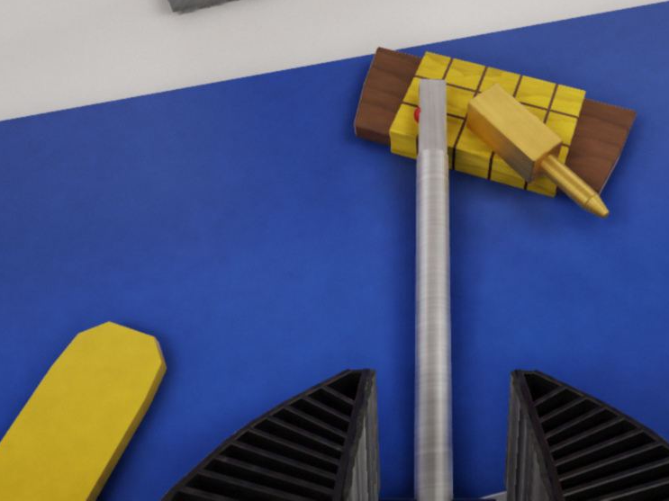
how far ahead of the gripper tips is the pin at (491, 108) along its axis
[centimetres] Use a full sentence. Along the gripper's pointing direction, the pin lies ahead of the fingertips by 6.4 centimeters.
how far ahead of the gripper tips is the blade along its axis
[centimetres] Use a full sentence. Along the gripper's pointing direction, the blade lies ahead of the fingertips by 2.6 centimeters.
how far ahead of the gripper tips is the shaft along its axis
[centimetres] Use a full sentence. Along the gripper's pointing direction, the shaft lies ahead of the fingertips by 1.5 centimeters.
how far ahead of the gripper tips is the surface at (351, 48) along its axis
[centimetres] Use a full sentence. Along the gripper's pointing direction, the surface at (351, 48) lies ahead of the fingertips by 11.2 centimeters.
What's the image-vertical offset of the pin from the gripper's line in the wrist camera in centimetres? Use a full sentence. In gripper coordinates, the vertical delta from the gripper's pointing axis to the pin is 5.1 centimeters up.
Gripper needs to go left or right to reach the blade? Use a full sentence. The lateral correction needed for the blade is to the left.
Verify: TCP axis passes within 3 centimeters of the surface at (351, 48). No.
